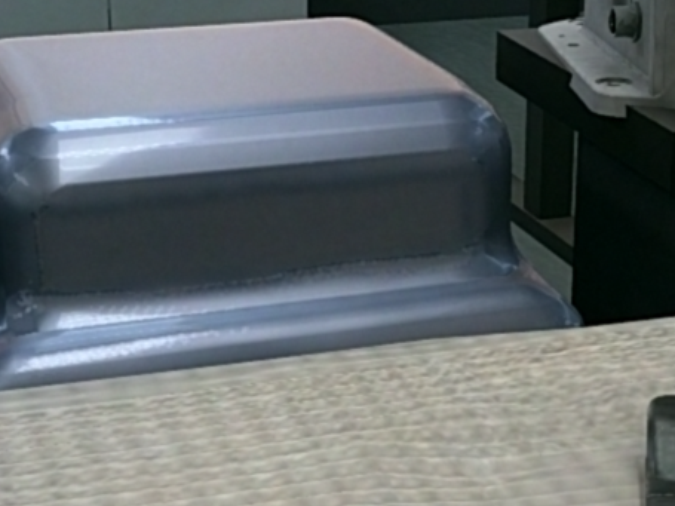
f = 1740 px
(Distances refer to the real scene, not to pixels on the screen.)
**Question:** How far apart, point to point, are the spot at [634, 373] and the spot at [497, 220]?
**Answer:** 237mm

**Question:** The spot at [58, 86] — depth?
**Answer:** 746mm

**Question:** How far away from the viewer does the spot at [66, 117] sit?
**Answer:** 698mm

